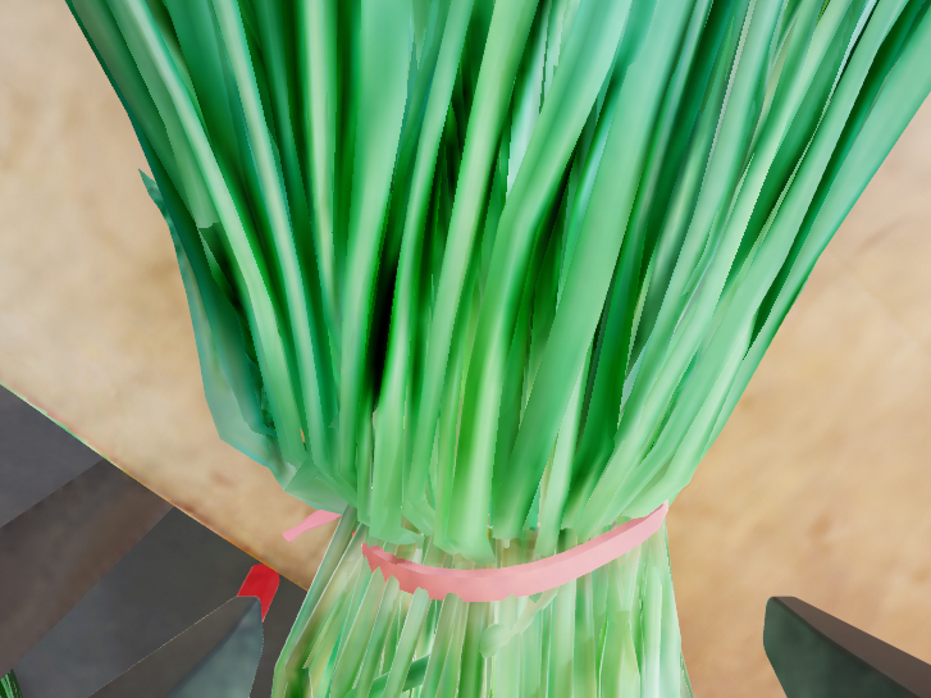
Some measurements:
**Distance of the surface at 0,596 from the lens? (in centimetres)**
27.3 cm or so.

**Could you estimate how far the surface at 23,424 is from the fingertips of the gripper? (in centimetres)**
That's about 31.3 cm.

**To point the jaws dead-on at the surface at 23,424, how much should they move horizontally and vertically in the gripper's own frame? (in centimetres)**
The gripper should go 23.5 cm left and 3.4 cm down.

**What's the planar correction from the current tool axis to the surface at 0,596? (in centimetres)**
It's 22.1 cm left and 10.2 cm down.

